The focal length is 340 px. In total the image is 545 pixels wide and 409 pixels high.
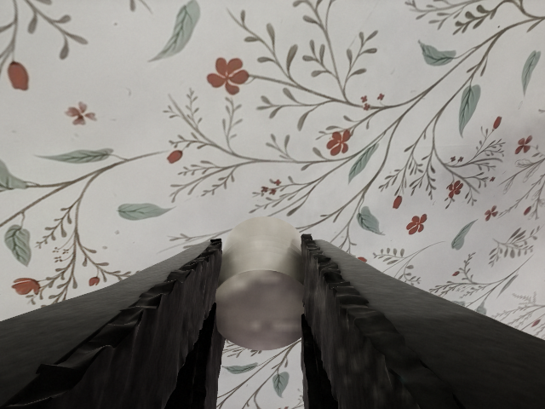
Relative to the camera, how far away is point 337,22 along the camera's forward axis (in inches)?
6.69

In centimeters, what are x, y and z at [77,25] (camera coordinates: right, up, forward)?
(-8.0, 7.3, 14.1)

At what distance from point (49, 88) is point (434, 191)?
0.761 feet

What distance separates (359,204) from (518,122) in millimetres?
123

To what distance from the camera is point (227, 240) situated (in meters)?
0.077

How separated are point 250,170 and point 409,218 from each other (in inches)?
4.91

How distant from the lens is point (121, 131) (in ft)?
0.537

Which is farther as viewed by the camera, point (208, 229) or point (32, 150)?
point (208, 229)

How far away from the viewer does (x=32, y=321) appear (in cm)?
2.8

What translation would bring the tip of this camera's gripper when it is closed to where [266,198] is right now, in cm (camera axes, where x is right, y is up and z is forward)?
(-0.2, 1.7, 12.9)

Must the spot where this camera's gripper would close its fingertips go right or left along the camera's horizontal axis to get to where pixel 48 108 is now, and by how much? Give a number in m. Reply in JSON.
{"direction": "left", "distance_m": 0.096}

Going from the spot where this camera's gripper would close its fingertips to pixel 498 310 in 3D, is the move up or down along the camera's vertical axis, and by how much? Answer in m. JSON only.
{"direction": "down", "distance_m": 0.090}

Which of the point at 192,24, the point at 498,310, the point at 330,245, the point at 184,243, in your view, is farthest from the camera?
the point at 498,310

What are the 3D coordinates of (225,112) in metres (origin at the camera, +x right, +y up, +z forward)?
(-0.024, 0.047, 0.174)

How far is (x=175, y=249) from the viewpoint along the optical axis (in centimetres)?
20.1

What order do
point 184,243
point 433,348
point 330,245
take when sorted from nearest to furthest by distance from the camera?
point 433,348, point 330,245, point 184,243

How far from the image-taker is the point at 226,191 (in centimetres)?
19.4

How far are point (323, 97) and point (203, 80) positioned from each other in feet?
0.210

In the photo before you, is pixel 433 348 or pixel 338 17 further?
pixel 338 17

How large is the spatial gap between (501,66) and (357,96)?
0.097 meters

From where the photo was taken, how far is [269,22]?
0.528 feet

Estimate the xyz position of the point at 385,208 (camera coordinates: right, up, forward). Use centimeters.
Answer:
(7.7, -0.3, 23.4)

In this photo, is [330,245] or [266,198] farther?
[266,198]

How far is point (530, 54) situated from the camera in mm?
212

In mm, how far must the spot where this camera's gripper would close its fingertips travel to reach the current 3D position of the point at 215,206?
126

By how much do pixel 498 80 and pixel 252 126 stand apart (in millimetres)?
158

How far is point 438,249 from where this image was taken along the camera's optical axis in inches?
10.60
